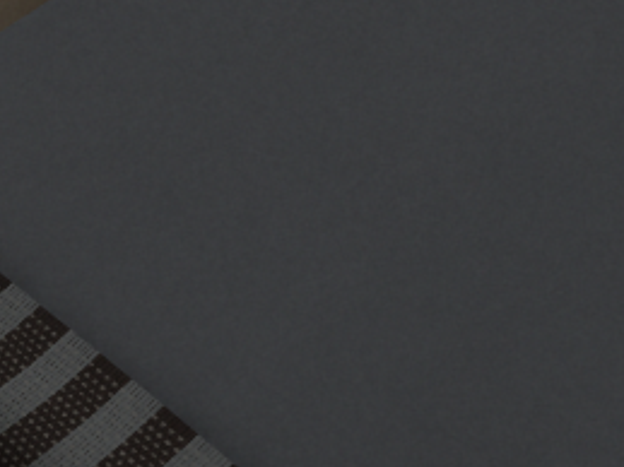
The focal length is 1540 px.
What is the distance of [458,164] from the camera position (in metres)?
0.354

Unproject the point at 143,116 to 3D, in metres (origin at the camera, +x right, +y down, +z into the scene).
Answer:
(-0.041, -0.029, 0.392)

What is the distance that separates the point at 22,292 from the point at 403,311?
87mm

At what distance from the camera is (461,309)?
32.3 centimetres

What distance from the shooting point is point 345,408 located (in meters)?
0.312

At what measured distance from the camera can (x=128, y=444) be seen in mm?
315

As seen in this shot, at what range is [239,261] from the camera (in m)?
0.349

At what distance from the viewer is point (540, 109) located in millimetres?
361

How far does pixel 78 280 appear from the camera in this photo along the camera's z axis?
356 millimetres

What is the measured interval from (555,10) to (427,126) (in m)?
0.049

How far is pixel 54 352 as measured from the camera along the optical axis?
0.338m

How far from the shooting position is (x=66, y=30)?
0.424 m

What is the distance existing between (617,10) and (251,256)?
11.1 cm

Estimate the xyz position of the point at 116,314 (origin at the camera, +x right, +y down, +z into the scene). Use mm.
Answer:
(-43, 18, 346)

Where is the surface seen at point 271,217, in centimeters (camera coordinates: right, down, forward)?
(-0.9, -0.3, 35.6)
